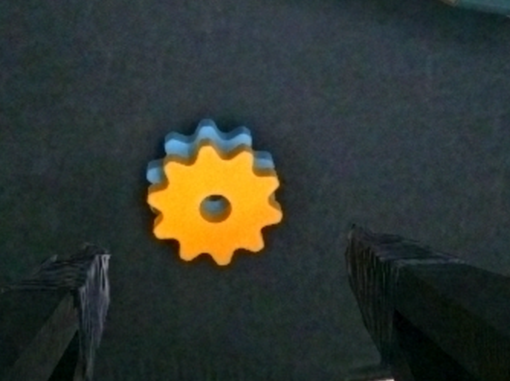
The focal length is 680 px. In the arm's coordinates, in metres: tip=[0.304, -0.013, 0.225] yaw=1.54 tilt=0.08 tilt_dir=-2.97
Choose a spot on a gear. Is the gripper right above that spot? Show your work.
Gear: pixel (183, 148)
Where the gripper would land: (208, 74)
Gap right in the picture ~ -0.010 m
Gap up in the picture ~ -0.027 m
Picture right, in the arm's axes = (cos(yaw), sin(yaw)) = (cos(1.54), sin(1.54)) = (0.031, 1.000)
Picture up, in the arm's axes = (-sin(yaw), cos(yaw)) = (-1.000, 0.031)
Move = gap right * picture right + gap up * picture up = -0.010 * (0.031, 1.000) + (-0.027) * (-1.000, 0.031) = (0.027, -0.011) m
New position = tip + move = (0.304, -0.013) + (0.027, -0.011) = (0.331, -0.024) m
Length of the move = sqrt(0.027**2 + (-0.011)**2) = 0.029 m
Lined up (within 0.02 m)? 0.029 >= 0.02, so no
